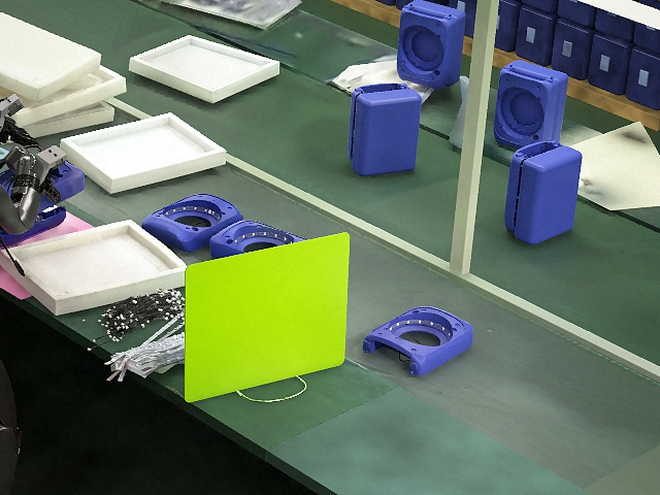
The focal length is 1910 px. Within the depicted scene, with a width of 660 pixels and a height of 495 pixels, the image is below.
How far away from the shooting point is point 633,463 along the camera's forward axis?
3.979 meters

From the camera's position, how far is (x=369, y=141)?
5.107m

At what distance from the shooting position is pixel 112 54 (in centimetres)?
584.6

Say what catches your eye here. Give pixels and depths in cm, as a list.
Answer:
- blue housing (458,330): 433.4 cm
- stacked white tray (45,70): 519.4 cm
- foam tray (112,169): 503.3 cm
- lime green panel (282,319): 408.7 cm

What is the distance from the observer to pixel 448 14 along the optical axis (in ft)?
18.097

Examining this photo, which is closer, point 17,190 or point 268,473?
point 17,190

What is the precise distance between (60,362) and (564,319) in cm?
172.4

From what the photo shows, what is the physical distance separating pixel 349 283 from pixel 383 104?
660 millimetres

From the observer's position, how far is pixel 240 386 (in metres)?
4.105

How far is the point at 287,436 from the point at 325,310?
322mm

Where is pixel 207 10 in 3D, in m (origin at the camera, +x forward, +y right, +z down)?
(6.192, -0.396, -0.766)

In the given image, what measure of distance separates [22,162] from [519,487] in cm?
140.3

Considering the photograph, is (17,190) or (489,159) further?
(489,159)

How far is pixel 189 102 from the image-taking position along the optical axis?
5545 mm

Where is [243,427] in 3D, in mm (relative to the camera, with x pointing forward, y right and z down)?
(3981, -179, 374)

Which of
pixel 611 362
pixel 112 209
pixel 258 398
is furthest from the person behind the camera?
pixel 112 209

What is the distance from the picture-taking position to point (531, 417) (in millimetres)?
4116

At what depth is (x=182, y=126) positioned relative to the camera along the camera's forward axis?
17.159ft
